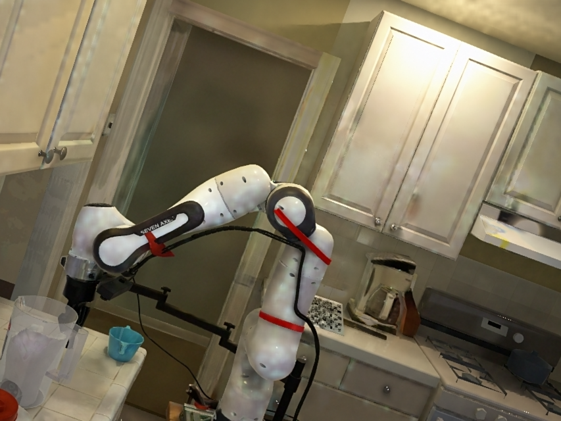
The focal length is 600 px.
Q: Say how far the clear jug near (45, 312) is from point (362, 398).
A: 167 cm
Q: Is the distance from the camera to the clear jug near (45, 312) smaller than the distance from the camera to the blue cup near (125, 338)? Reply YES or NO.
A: YES
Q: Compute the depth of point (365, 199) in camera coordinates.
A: 279 cm
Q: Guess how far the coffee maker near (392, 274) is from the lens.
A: 295 cm
